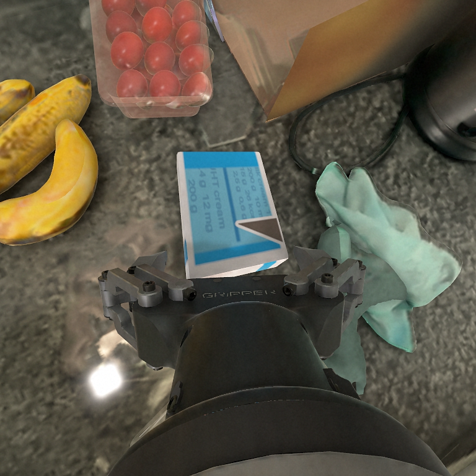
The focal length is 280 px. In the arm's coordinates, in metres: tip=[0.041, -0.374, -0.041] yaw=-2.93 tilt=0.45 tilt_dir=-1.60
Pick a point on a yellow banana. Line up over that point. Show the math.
Yellow banana: at (70, 98)
Spot straight below the gripper: (228, 247)
Error right in the picture: about -0.129 m
Error up in the picture: about 0.127 m
Picture right, in the arm's axes = (cos(yaw), sin(yaw)) = (cos(-2.93), sin(-2.93)) = (-0.978, -0.210)
Picture up, in the arm's axes = (-sin(yaw), cos(yaw)) = (0.210, -0.978)
Move = error right * picture right + error up * picture up = -0.129 * (-0.978, -0.210) + 0.127 * (0.210, -0.978) = (0.153, -0.097) m
Goal = tip + move = (0.041, -0.374) + (0.153, -0.097) = (0.194, -0.471) m
Distance to move = sqrt(0.153^2 + (-0.097)^2) = 0.181 m
Lined up already (within 0.02 m)? 0.181 >= 0.02, so no
